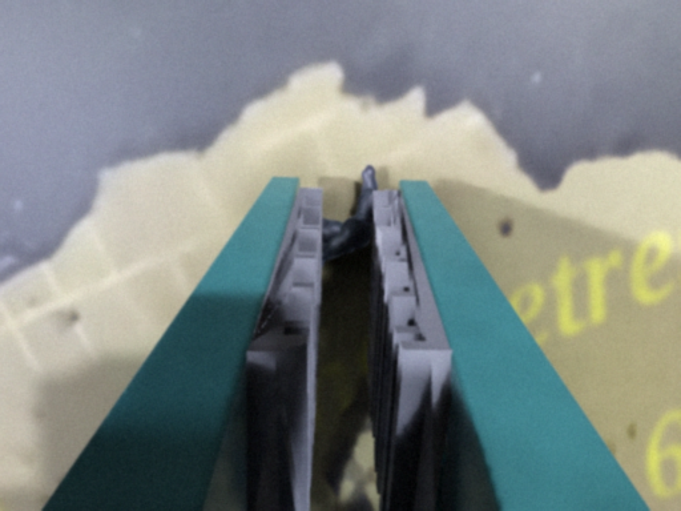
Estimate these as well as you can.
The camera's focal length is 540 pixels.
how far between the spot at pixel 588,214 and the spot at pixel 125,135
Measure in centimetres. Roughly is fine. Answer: 8 cm.
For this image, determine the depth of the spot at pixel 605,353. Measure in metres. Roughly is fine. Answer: 0.09 m.
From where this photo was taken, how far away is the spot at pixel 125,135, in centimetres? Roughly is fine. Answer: 9 cm.
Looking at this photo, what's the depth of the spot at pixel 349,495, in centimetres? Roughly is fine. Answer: 10 cm.
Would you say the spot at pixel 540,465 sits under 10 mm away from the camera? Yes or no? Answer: No.
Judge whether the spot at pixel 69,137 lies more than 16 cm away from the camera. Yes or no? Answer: No.
